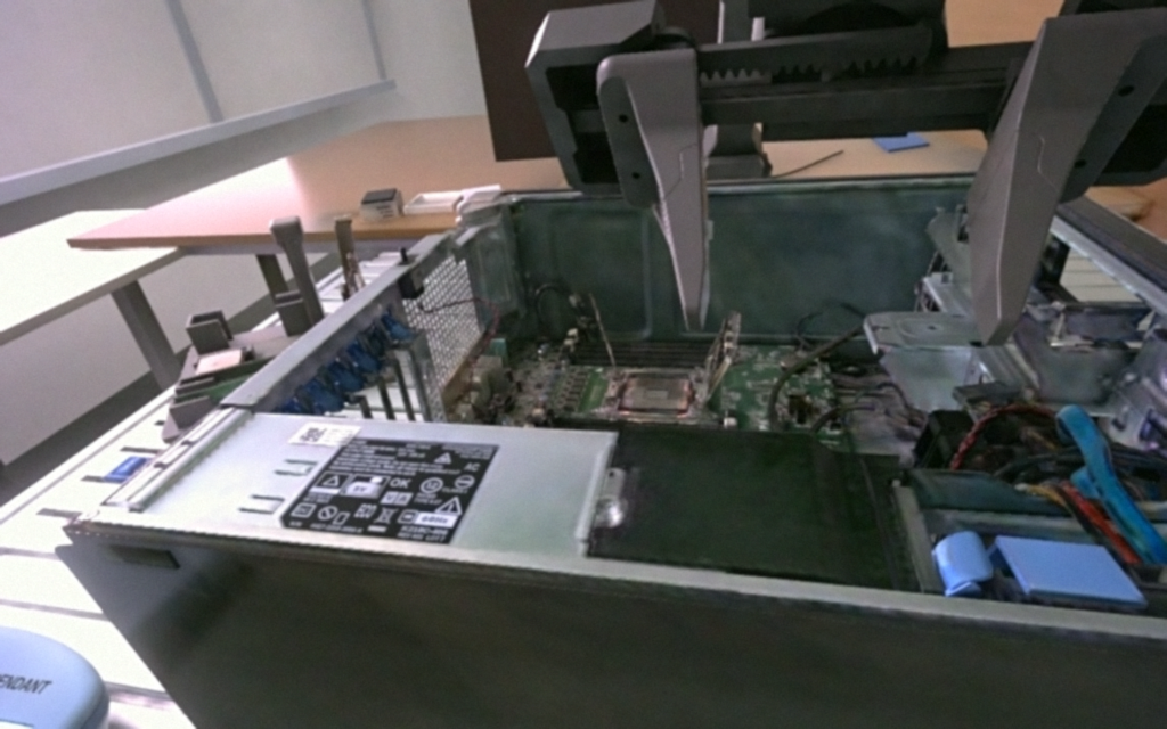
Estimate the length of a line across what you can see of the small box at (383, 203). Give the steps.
True size ≈ 10.8 cm
Opposite edges: (359, 207), (403, 201)
Size in pixels = √((403 − 359)² + (207 − 201)²) = 44 px
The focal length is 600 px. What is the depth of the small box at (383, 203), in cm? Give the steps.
Distance = focal length × true size / size in pixels = 600 × 10.8 / 44 = 147.3 cm
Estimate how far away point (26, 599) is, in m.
0.409
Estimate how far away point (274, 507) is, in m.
0.211
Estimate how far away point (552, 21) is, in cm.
18.5
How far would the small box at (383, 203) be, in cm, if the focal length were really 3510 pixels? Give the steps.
Distance = focal length × true size / size in pixels = 3510 × 10.8 / 44 = 861.5 cm
